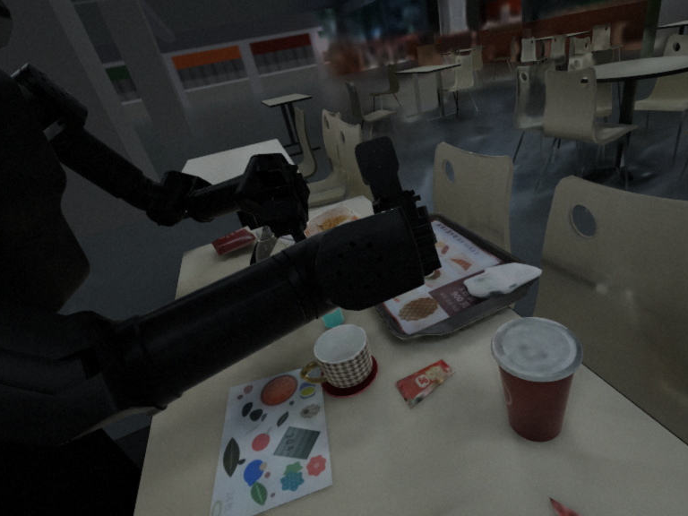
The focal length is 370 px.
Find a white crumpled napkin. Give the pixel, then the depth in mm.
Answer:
(490, 282), 615 mm

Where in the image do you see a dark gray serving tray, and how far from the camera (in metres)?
[520,293], 0.589 metres

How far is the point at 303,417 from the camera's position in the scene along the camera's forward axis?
0.53 meters

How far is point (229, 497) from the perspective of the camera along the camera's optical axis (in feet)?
1.50

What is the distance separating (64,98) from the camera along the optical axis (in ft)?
2.51

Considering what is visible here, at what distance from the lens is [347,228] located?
0.32 m

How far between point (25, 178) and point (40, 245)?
97 millimetres

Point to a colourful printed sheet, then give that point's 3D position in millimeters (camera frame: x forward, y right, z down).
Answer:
(268, 415), at (547, -104, 226)

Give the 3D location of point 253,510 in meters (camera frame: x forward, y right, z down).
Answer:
(0.434, -0.100, 0.286)

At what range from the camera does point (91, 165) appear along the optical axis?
840 mm

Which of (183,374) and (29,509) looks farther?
(29,509)

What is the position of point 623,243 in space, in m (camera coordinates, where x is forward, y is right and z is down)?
(0.652, 0.546, -0.029)

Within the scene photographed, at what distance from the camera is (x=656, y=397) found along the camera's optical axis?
2.248ft

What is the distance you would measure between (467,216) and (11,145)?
1017mm

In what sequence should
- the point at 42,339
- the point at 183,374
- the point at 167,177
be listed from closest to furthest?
1. the point at 42,339
2. the point at 183,374
3. the point at 167,177

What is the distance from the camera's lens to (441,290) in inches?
26.69

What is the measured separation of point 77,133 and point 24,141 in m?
0.21

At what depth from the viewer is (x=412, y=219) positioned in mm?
389

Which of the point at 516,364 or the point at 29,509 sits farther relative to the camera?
the point at 29,509

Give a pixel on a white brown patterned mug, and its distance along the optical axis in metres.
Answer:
[343, 370], 0.516 metres

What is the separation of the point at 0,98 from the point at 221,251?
21.59 inches
